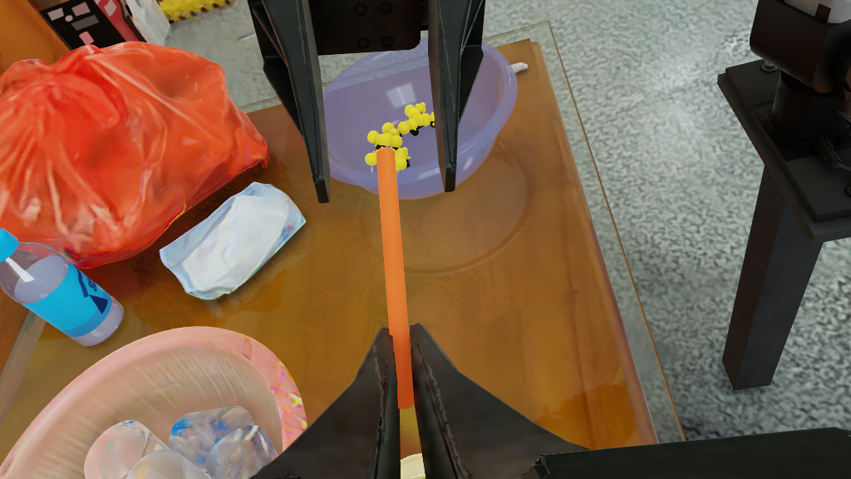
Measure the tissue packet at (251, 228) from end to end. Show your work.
Physical span ≈ 14.5 cm
Edge pixels: (180, 282), (291, 199)
Span in pixels = √((291 − 180)² + (282 − 199)²) = 139 px
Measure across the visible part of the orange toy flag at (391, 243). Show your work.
Physical span ≈ 5.9 cm
Edge pixels: (384, 147), (405, 408)
Span in pixels = √((405 − 384)² + (408 − 147)²) = 262 px
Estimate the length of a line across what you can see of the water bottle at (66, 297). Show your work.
Physical span ≈ 13.2 cm
Edge pixels: (9, 256), (114, 332)
Span in pixels = √((114 − 9)² + (332 − 256)²) = 130 px
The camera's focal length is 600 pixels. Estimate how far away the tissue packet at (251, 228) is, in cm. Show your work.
Distance from the camera = focal length × physical span ÷ span in pixels = 600 × 14.5 ÷ 139 = 62.6 cm
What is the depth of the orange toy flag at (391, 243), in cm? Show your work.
Distance from the camera = focal length × physical span ÷ span in pixels = 600 × 5.9 ÷ 262 = 13.5 cm
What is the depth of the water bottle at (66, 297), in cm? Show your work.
Distance from the camera = focal length × physical span ÷ span in pixels = 600 × 13.2 ÷ 130 = 60.9 cm
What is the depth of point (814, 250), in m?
0.66
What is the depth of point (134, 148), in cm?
60.9
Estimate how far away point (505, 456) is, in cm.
6.8
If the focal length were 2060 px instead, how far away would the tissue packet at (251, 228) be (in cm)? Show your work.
Distance from the camera = focal length × physical span ÷ span in pixels = 2060 × 14.5 ÷ 139 = 214.9 cm
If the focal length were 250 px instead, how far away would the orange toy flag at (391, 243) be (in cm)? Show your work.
Distance from the camera = focal length × physical span ÷ span in pixels = 250 × 5.9 ÷ 262 = 5.6 cm
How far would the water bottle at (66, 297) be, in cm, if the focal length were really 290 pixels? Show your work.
Distance from the camera = focal length × physical span ÷ span in pixels = 290 × 13.2 ÷ 130 = 29.4 cm
